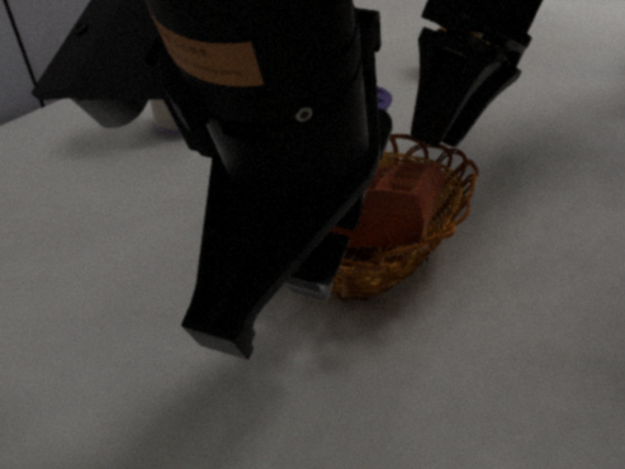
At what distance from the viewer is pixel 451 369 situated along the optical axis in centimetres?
29.0

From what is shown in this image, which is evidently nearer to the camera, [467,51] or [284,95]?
[284,95]

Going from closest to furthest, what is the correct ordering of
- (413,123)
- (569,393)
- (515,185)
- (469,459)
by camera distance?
(469,459)
(569,393)
(413,123)
(515,185)

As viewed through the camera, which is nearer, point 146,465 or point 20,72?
point 146,465

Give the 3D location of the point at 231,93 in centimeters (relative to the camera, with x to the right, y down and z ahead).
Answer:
(-2.3, -4.0, 15.7)

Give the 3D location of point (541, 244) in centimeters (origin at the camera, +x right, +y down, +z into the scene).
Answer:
(16.3, 0.7, 37.9)

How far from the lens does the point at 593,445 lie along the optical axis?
24.9cm

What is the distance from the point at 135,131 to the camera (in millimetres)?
552

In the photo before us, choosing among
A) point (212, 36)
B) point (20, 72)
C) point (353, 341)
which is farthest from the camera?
point (20, 72)

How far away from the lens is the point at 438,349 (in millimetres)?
303

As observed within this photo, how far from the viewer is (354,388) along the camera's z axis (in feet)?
0.929

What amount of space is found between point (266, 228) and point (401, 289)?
0.166 m

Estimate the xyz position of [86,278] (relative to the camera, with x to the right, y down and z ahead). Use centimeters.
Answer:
(-14.7, 2.9, 36.7)

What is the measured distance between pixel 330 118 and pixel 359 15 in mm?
102

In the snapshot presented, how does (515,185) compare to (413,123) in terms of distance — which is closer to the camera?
(413,123)

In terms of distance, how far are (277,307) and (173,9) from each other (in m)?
0.222

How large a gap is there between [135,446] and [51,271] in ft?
0.531

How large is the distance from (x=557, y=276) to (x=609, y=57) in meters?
0.495

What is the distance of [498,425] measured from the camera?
26.0 cm

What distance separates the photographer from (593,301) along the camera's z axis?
1.081 feet

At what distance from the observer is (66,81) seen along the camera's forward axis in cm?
20.0

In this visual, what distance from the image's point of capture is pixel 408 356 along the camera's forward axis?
29.9cm

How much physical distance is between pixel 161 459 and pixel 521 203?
1.038 feet
